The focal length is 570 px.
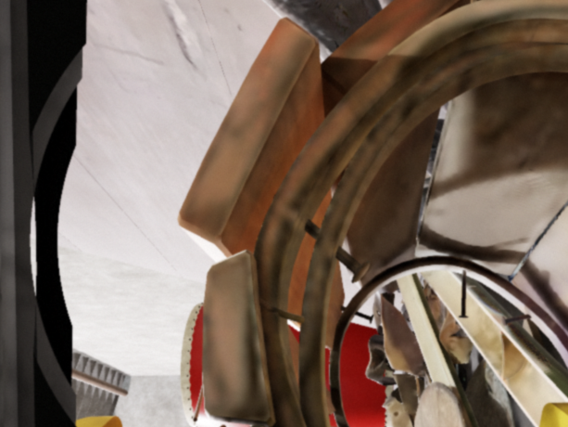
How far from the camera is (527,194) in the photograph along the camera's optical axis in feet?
0.69

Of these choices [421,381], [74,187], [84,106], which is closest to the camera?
[421,381]

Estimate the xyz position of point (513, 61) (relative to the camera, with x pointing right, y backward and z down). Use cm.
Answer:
(4.7, -11.5, -3.1)

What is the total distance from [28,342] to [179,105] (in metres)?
0.91

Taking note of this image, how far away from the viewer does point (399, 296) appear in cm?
142.4

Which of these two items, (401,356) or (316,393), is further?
(401,356)

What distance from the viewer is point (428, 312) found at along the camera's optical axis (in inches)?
26.25

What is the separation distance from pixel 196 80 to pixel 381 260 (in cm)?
60.4

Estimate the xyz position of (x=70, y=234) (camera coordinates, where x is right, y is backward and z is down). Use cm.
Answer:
(-67.4, -186.0, 6.8)

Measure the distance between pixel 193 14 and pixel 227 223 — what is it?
0.65 m

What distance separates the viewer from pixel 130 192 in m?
1.33

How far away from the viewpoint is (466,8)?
10.8 centimetres

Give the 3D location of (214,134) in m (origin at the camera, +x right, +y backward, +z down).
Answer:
(-0.112, -0.946, -0.129)

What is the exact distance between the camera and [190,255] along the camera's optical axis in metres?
1.67

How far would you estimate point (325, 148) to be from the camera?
10.6 centimetres

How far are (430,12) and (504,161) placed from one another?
0.09 m

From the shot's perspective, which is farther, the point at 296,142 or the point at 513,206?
the point at 513,206

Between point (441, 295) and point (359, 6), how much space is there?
1.054ft

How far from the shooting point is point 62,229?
1837 mm

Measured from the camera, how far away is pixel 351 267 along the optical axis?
0.11 meters

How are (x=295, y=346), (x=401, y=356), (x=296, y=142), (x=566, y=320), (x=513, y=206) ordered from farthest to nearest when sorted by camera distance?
(x=401, y=356)
(x=566, y=320)
(x=513, y=206)
(x=295, y=346)
(x=296, y=142)

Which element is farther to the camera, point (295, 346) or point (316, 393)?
point (295, 346)
